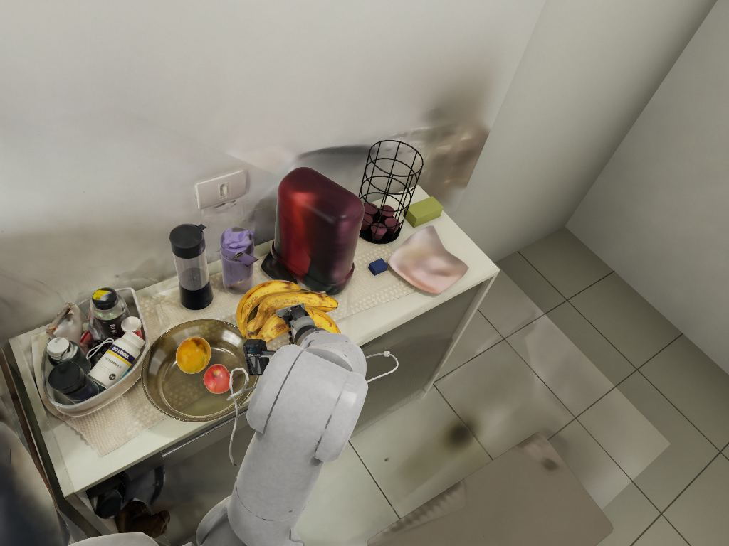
From the camera's viewpoint, the farther of the point at <546, 522> and the point at <63, 193> is the point at <546, 522>.
In camera coordinates, the olive-green box near <416, 216> has a depth of 1.58 metres.
The distance from the camera to the pale pink curved sheet near <433, 264> is 1.47 metres.
The 3D distance between the olive-green box near <416, 216> and the orange fruit near <187, 355> comes to 0.78 metres.
The estimated depth of the orange fruit near <187, 355> from the camera is 1.15 metres.
The actual distance between the pale pink curved sheet near <433, 264> and the point at <142, 60> is close to 0.87 metres.
The estimated distance from the point at <546, 522> to the point at <274, 286> is 1.57 metres.
